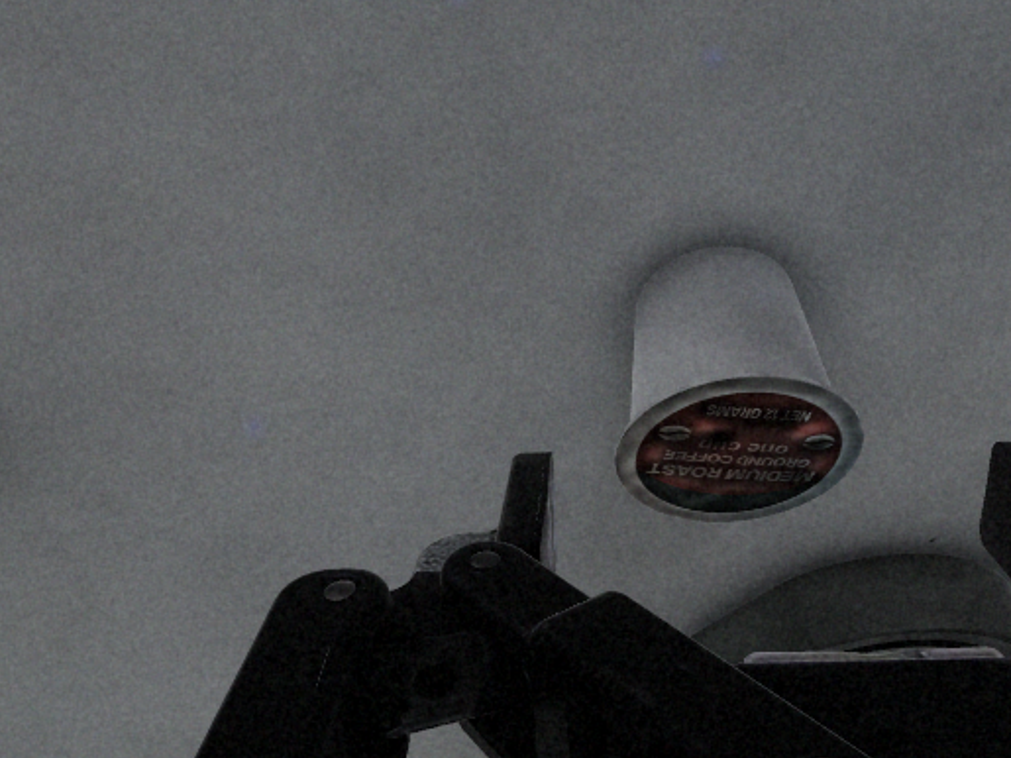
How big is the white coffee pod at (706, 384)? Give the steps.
Actual span ≈ 5.9 cm
Endpoints: (651, 275), (772, 514)
Span in the image = √((772 - 651)² + (514 - 275)²) = 268 px
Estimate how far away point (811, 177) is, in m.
0.173
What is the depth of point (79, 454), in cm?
23.9
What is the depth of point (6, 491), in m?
0.252
